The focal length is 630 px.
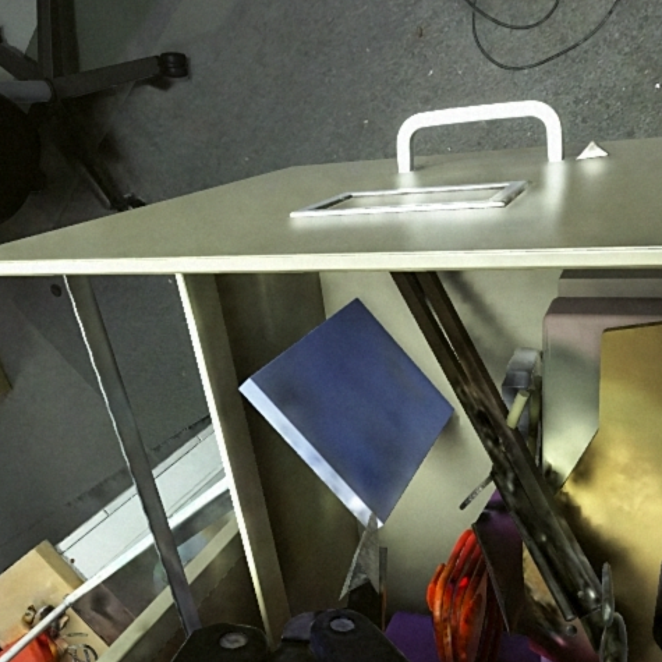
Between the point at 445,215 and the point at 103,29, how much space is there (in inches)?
71.21

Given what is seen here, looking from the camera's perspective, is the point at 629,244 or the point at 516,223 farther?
the point at 516,223

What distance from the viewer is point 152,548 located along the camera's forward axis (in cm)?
102.0

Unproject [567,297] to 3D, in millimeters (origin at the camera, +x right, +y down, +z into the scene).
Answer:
(145, -20, 381)

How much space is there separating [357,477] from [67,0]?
71.07 inches

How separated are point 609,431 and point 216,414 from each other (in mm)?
243

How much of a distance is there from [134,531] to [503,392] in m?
1.082

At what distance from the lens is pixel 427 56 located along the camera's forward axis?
1.437m

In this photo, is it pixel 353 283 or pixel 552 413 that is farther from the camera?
pixel 353 283

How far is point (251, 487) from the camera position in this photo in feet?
1.463

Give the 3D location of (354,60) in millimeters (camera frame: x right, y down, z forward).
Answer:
(59, -599, 1511)

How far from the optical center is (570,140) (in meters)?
1.358

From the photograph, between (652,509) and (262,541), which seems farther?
(262,541)

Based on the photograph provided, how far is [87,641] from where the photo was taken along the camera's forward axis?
3.981 ft

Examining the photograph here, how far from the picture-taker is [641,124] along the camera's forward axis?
1.289 metres

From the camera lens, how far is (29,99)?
1.691 metres

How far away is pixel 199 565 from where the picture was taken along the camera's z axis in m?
0.433
